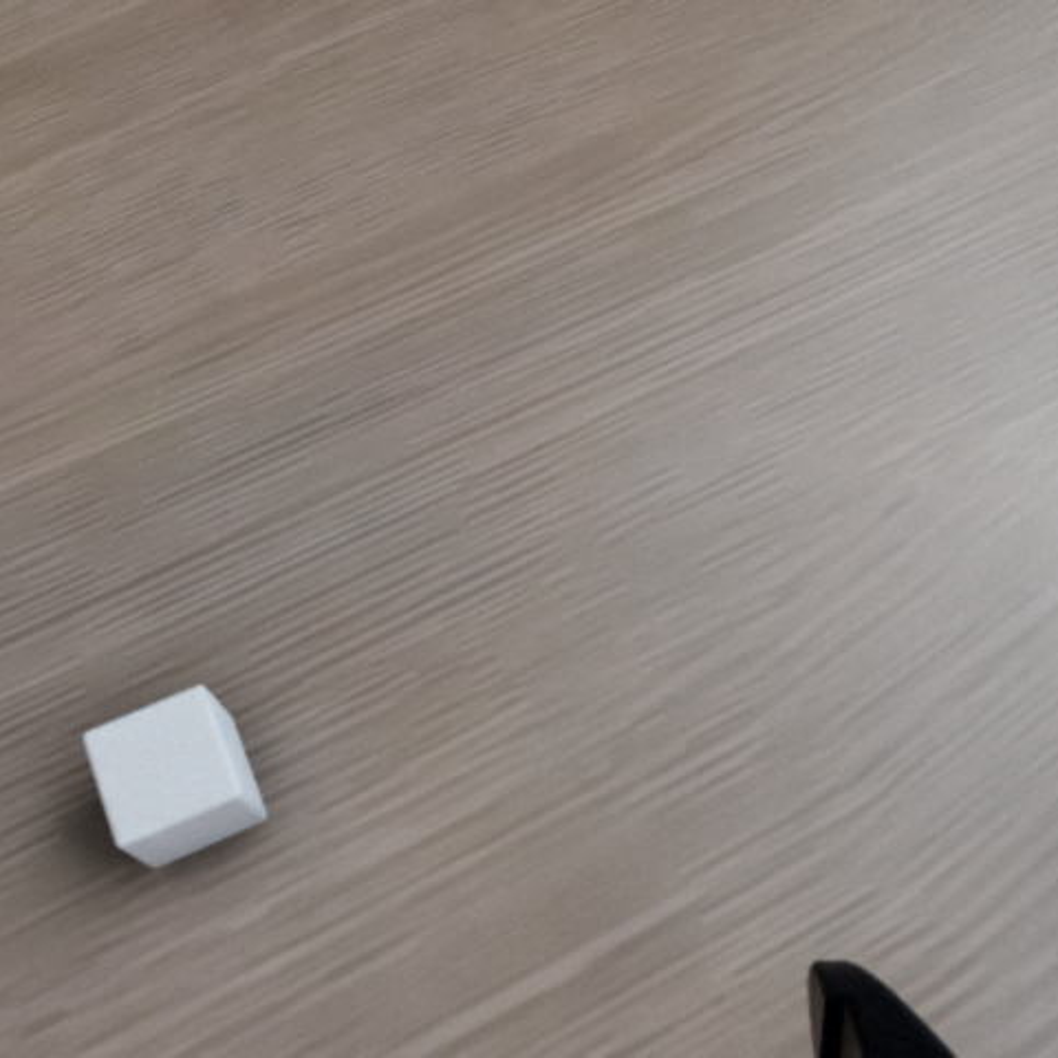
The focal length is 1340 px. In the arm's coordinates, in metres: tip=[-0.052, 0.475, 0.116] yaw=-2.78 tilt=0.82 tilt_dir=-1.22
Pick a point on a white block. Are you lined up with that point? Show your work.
White block: at (179, 787)
Where the gripper would land if lowered vertically: (631, 1020)
Offset right in the picture ≈ -0.070 m
Offset up in the picture ≈ 0.033 m
Picture right, in the arm's axes = (cos(yaw), sin(yaw)) = (cos(-2.78), sin(-2.78)) = (-0.935, -0.354)
Picture up, in the arm's axes = (-sin(yaw), cos(yaw)) = (0.354, -0.935)
Move = offset right × picture right + offset up × picture up = -0.070 × (-0.935, -0.354) + 0.033 × (0.354, -0.935) = (0.077, -0.006) m
Goal = tip + move = (-0.052, 0.475) + (0.077, -0.006) = (0.025, 0.469) m
Distance to move = √(0.077² + (-0.006)²) = 0.077 m
Lined up (within 0.02 m)? 0.077 ≥ 0.02, so no
